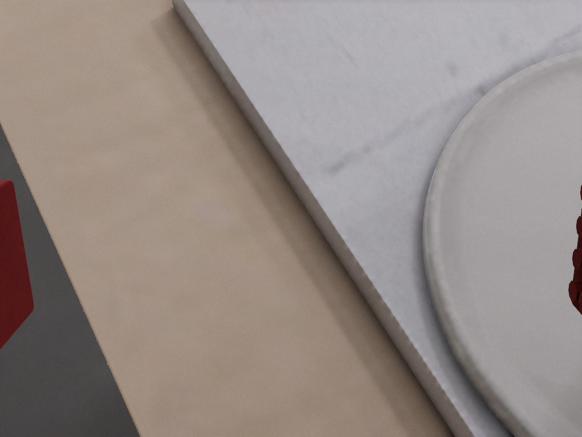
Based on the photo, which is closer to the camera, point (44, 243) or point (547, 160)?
point (547, 160)

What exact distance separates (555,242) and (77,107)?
0.228 m

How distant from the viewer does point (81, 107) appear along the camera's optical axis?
324 mm

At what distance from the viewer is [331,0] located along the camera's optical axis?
33.3 cm

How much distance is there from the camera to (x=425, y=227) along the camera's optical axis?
267 mm

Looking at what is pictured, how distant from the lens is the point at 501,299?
25.1cm

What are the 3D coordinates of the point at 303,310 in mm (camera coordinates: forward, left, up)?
(278, -5, -39)

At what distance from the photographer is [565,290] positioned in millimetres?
253

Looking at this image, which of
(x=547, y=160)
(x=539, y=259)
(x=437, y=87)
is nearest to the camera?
(x=539, y=259)

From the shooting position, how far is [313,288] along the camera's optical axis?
0.283 metres

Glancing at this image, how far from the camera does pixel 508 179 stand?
0.907ft

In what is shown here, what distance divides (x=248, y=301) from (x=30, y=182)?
117 mm

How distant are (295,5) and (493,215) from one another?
5.78 inches

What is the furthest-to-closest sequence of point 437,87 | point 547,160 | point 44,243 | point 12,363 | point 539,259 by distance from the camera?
point 44,243 > point 12,363 > point 437,87 > point 547,160 > point 539,259

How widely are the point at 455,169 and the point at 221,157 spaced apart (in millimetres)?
108

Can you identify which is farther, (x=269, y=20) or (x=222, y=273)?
(x=269, y=20)

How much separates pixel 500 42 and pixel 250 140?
13.1cm

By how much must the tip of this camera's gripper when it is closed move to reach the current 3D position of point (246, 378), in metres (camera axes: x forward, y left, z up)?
(0.153, 0.019, -0.064)

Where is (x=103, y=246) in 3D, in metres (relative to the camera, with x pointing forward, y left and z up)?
(0.290, 0.082, -0.012)

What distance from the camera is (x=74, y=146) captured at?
1.029 ft

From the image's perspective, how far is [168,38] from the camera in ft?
1.136

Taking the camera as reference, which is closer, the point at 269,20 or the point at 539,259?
the point at 539,259

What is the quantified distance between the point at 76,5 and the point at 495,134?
0.229 metres

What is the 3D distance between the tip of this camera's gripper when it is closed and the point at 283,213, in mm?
188

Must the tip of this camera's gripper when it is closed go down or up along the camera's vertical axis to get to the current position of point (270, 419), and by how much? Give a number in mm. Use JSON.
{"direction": "down", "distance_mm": 79}

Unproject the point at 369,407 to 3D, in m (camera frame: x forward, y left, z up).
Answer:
(0.260, -0.031, -0.075)

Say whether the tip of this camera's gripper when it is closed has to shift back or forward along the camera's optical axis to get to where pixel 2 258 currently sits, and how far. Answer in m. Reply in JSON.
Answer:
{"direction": "back", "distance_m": 0.018}
